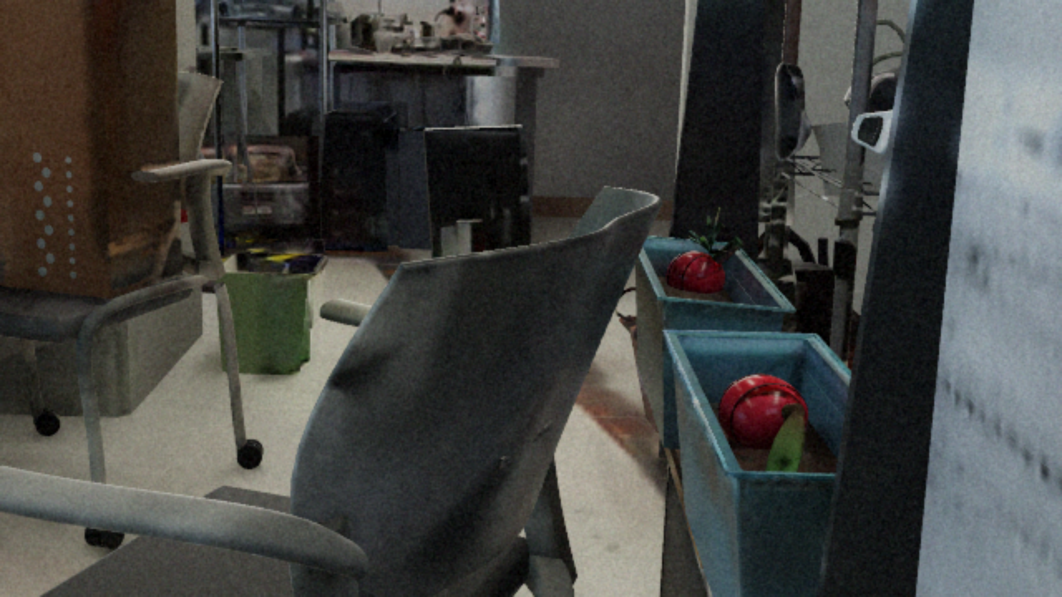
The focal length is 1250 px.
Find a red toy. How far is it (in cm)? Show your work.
Pixel: (780, 410)
Opposite edges: (746, 447), (797, 391)
Apparent size = sqrt((797 - 746)^2 + (447 - 391)^2) = 76 px
Physical size: about 4.4 cm
Distance = focal length * physical size / apparent size = 1250 * 4.4 / 76 = 72.4 cm
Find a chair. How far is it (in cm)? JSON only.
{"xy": [369, 493], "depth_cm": 79.5}
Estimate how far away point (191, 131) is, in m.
2.435
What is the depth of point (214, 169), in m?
2.385
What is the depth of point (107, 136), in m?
2.107
